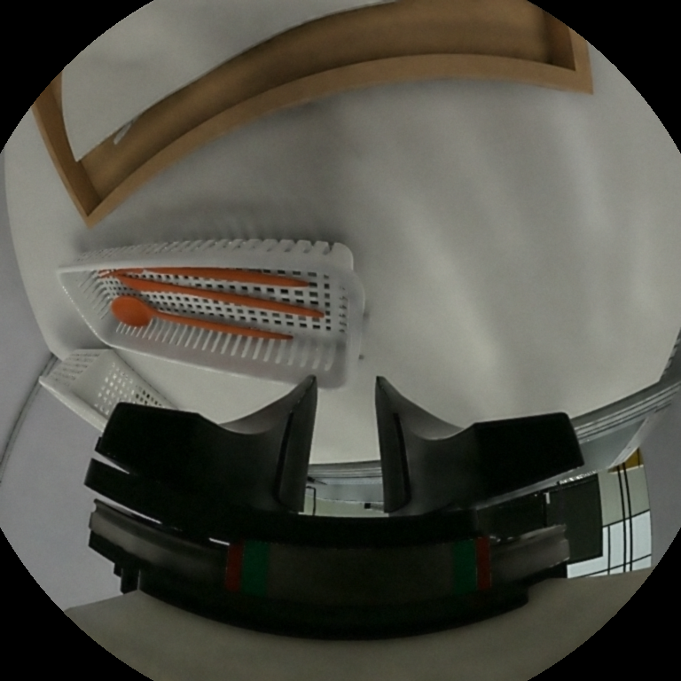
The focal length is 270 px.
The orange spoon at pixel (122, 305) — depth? 7.5 in
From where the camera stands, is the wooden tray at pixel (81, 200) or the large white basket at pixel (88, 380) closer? the wooden tray
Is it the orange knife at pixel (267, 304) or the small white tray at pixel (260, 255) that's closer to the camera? the small white tray
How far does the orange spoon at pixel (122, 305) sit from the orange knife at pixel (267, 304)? 6.2 in
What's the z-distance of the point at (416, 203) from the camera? 4.5 in
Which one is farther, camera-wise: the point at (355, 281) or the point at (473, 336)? the point at (473, 336)
